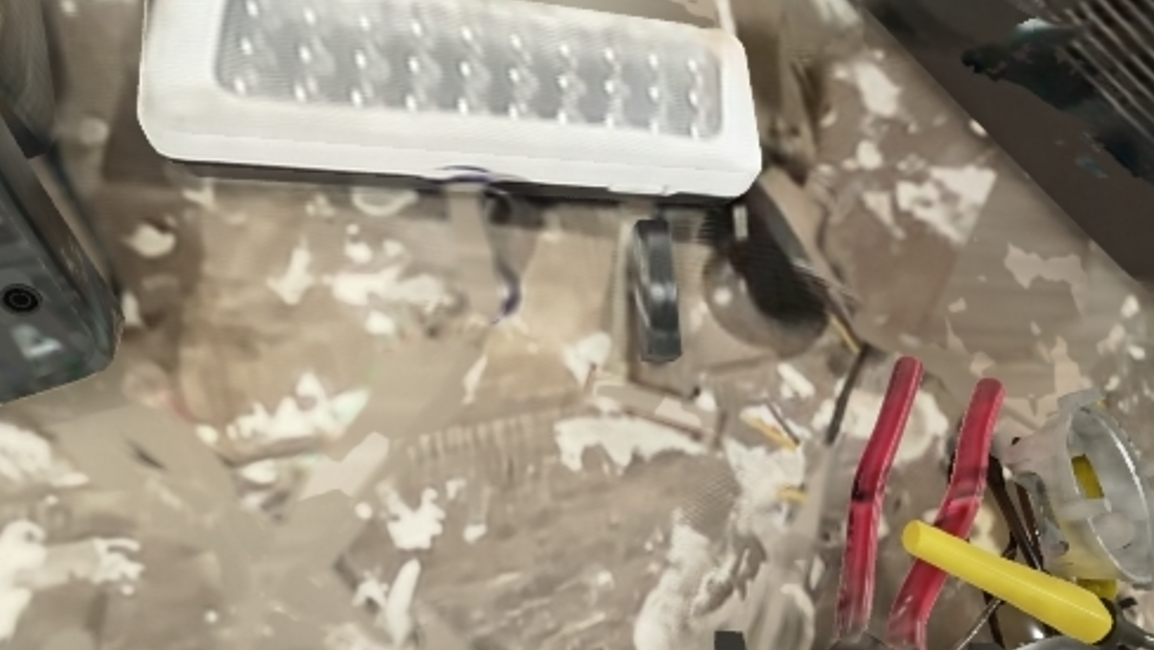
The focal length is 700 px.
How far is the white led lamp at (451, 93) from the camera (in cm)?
27.8
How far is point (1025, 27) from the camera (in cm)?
36.2
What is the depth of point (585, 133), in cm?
30.3
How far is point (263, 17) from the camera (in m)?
0.27
